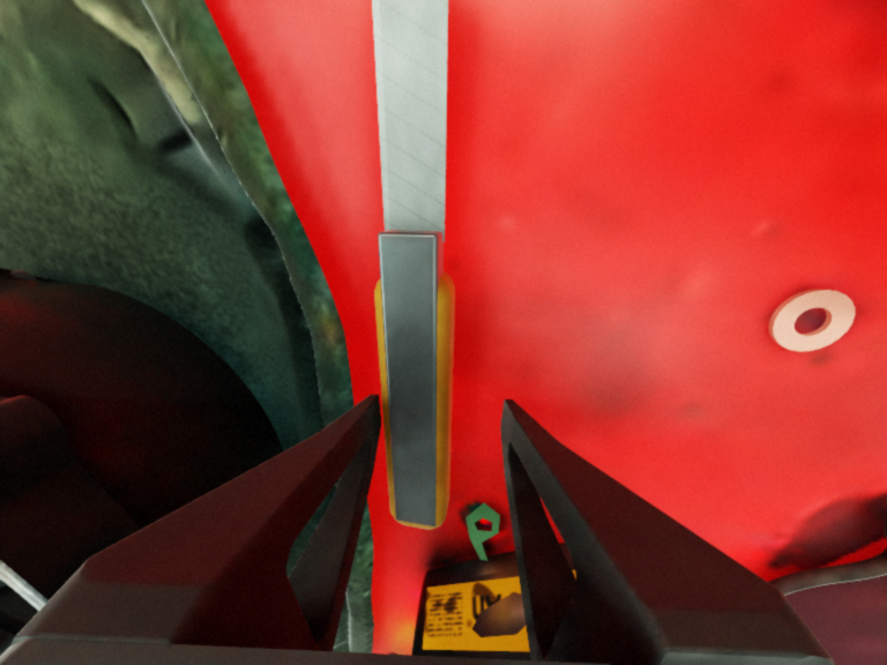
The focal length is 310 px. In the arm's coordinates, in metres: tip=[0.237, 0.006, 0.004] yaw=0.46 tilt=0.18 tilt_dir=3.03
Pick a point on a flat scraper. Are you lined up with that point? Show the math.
Flat scraper: at (419, 58)
Going straight down, the gripper lands at: (444, 398)
Offset right in the picture: about -0.007 m
Offset up in the picture: about 0.101 m
Picture right, in the arm's axes = (cos(yaw), sin(yaw)) = (cos(0.46), sin(0.46)) = (0.896, 0.444)
Picture up, in the arm's axes = (-sin(yaw), cos(yaw)) = (-0.444, 0.896)
Move = offset right * picture right + offset up * picture up = -0.007 * (0.896, 0.444) + 0.101 * (-0.444, 0.896) = (-0.051, 0.087) m
Goal = tip + move = (0.237, 0.006) + (-0.051, 0.087) = (0.186, 0.093) m
Distance to move = sqrt((-0.051)^2 + 0.087^2) = 0.101 m
Lined up (within 0.02 m)? 0.101 >= 0.02, so no
